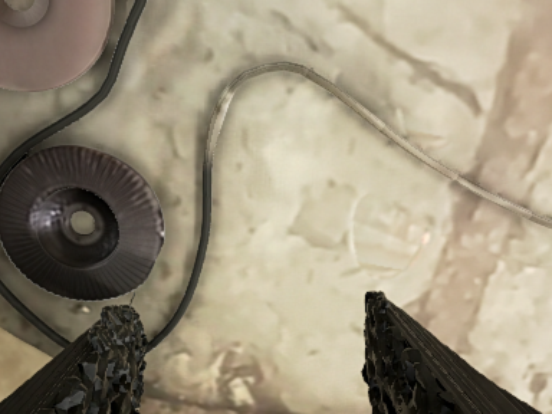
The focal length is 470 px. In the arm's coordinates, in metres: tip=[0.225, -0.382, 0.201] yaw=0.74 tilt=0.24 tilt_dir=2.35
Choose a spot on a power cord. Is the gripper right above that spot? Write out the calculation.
Power cord: at (440, 167)
Going straight down, the gripper lands at: (256, 147)
Offset right in the picture ≈ 0.115 m
Offset up in the picture ≈ -0.015 m
Picture right, in the arm's axes = (cos(yaw), sin(yaw)) = (cos(0.74), sin(0.74)) = (0.738, 0.674)
Picture up, in the arm's axes = (-sin(yaw), cos(yaw)) = (-0.674, 0.738)
Move = offset right × picture right + offset up × picture up = 0.115 × (0.738, 0.674) + (-0.015) × (-0.674, 0.738) = (0.095, 0.066) m
Goal = tip + move = (0.225, -0.382) + (0.095, 0.066) = (0.320, -0.316) m
Length of the move = √(0.095² + 0.066²) = 0.116 m
Lined up (within 0.02 m)? 0.116 ≥ 0.02, so no
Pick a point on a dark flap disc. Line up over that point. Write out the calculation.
Dark flap disc: at (55, 177)
Going straight down, the gripper lands at: (256, 147)
Offset right in the picture ≈ -0.121 m
Offset up in the picture ≈ -0.013 m
Picture right, in the arm's axes = (cos(yaw), sin(yaw)) = (cos(0.74), sin(0.74)) = (0.738, 0.674)
Picture up, in the arm's axes = (-sin(yaw), cos(yaw)) = (-0.674, 0.738)
Move = offset right × picture right + offset up × picture up = -0.121 × (0.738, 0.674) + (-0.013) × (-0.674, 0.738) = (-0.081, -0.091) m
Goal = tip + move = (0.225, -0.382) + (-0.081, -0.091) = (0.144, -0.473) m
Length of the move = √((-0.081)² + (-0.091)²) = 0.122 m
Lined up to begin with (within 0.02 m)? 0.122 ≥ 0.02, so no
